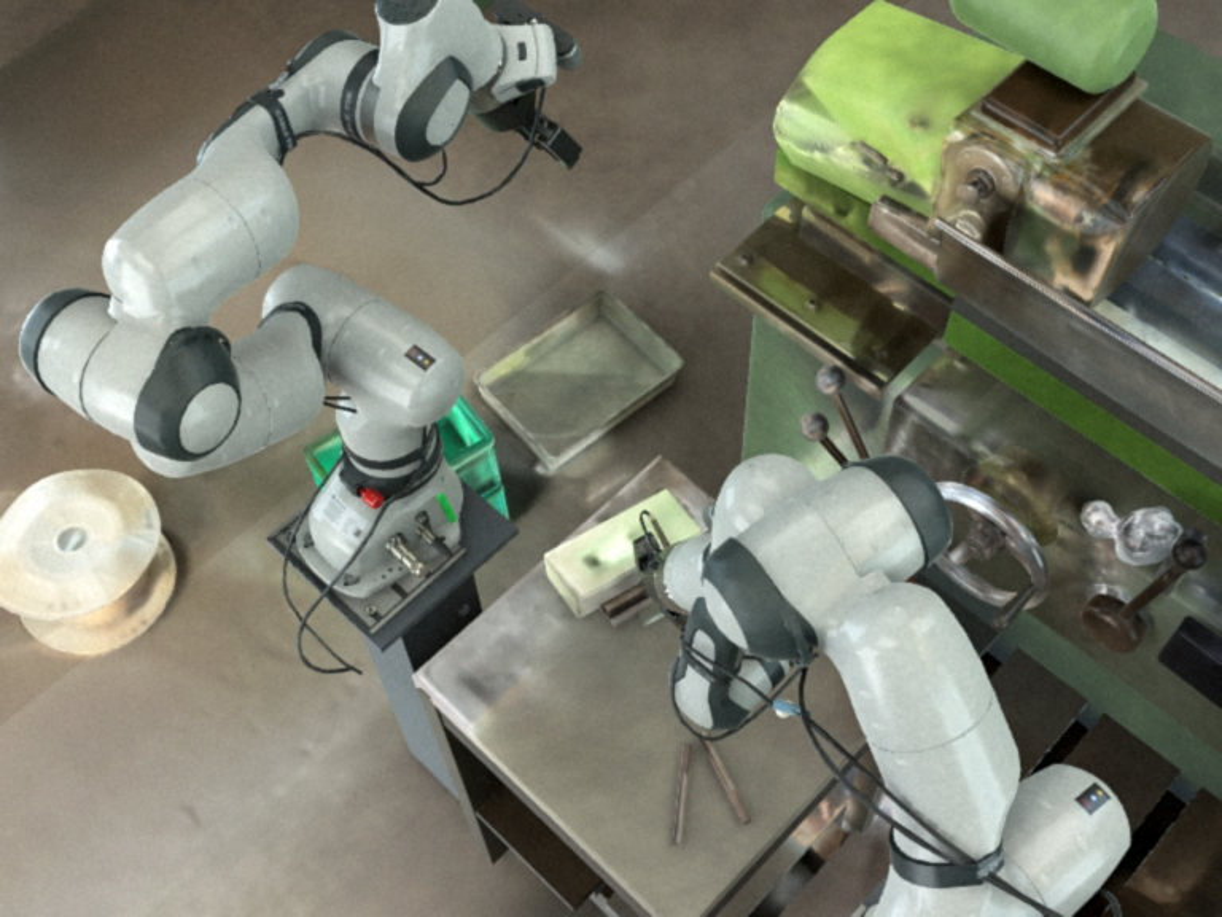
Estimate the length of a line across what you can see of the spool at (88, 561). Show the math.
Real size ≈ 34.6 cm
Edges: (88, 470), (88, 654)
Size in the image = 654 − 470 = 184 px
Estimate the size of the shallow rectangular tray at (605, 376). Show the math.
Real size ≈ 36.1 cm
Edges: (509, 424), (647, 325)
Size in the image = √((647 − 509)² + (424 − 325)²) = 170 px
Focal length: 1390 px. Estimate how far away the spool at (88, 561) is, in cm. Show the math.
Distance = focal length × real size ÷ size in the image = 1390 × 34.6 ÷ 184 = 261.4 cm
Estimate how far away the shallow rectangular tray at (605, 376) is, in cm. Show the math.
Distance = focal length × real size ÷ size in the image = 1390 × 36.1 ÷ 170 = 295.2 cm
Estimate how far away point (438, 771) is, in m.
2.39
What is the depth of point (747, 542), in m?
1.14
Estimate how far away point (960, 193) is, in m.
1.61
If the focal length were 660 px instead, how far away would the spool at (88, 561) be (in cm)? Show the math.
Distance = focal length × real size ÷ size in the image = 660 × 34.6 ÷ 184 = 124.1 cm
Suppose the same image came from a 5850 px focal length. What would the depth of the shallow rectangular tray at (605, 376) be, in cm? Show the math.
Distance = focal length × real size ÷ size in the image = 5850 × 36.1 ÷ 170 = 1242.3 cm
